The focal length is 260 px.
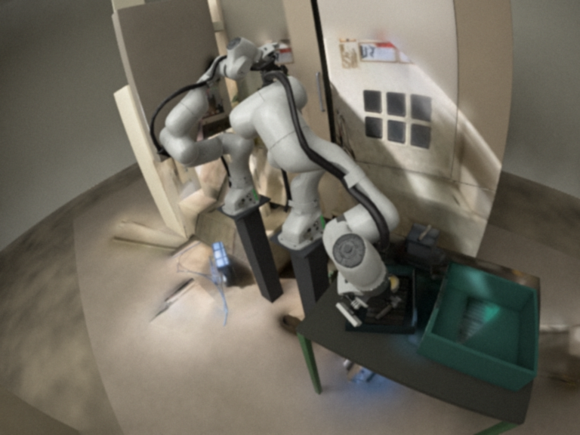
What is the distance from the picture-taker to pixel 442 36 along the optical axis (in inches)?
27.06

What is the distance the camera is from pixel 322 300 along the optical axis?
887 mm

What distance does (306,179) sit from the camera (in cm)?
95.6

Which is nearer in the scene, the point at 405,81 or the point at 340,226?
the point at 340,226

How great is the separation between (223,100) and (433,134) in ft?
3.627

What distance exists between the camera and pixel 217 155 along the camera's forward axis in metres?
1.163

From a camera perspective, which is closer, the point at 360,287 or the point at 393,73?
the point at 360,287

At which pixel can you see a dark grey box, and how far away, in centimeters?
(422,251), 93.8 centimeters

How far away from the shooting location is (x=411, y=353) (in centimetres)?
65.6

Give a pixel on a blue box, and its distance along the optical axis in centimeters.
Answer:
(226, 266), 191.0 centimeters

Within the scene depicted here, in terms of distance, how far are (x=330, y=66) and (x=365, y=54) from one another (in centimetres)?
18.1

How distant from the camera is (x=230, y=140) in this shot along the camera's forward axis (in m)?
1.201

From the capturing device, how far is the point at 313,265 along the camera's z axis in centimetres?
116.7

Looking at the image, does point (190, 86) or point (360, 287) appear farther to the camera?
point (190, 86)

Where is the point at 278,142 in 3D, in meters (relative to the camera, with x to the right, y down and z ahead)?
(-0.025, -0.161, 0.552)

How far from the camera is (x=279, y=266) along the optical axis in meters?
2.010

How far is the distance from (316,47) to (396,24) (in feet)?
1.291

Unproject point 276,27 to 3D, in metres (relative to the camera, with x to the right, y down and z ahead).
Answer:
(-0.065, -0.940, 1.074)

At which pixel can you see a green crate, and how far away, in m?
(501, 339), 0.583 m

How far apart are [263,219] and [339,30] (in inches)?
54.84
